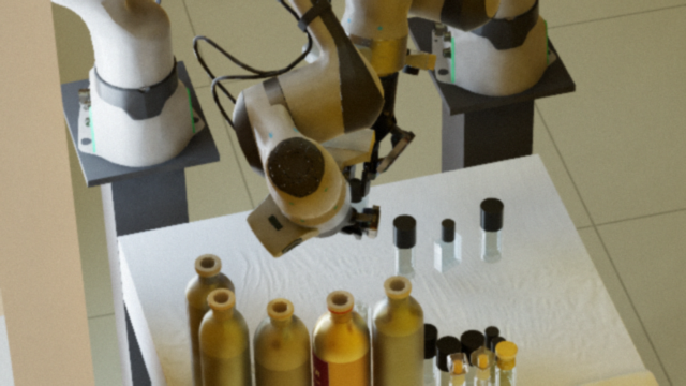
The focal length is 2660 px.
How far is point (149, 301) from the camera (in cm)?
361.2
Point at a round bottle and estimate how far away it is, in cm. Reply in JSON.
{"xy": [404, 260], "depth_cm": 360.6}
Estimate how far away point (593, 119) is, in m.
5.180
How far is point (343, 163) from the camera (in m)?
3.329
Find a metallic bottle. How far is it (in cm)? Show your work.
Pixel: (287, 342)
Endpoints: (254, 349), (310, 349)
Span in the image = 310 - 254 = 56 px
Physical span: about 7.1 cm
Distance = focal length * physical span / span in the image = 2660 * 7.1 / 56 = 337.2 cm
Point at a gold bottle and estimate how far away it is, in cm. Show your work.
Pixel: (353, 350)
Endpoints: (312, 348), (370, 347)
Span in the image = sqrt((370 - 312)^2 + (348 - 347)^2) = 58 px
Physical span: about 7.4 cm
Distance = focal length * physical span / span in the image = 2660 * 7.4 / 58 = 339.4 cm
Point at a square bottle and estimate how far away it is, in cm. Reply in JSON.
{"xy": [445, 256], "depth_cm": 362.2}
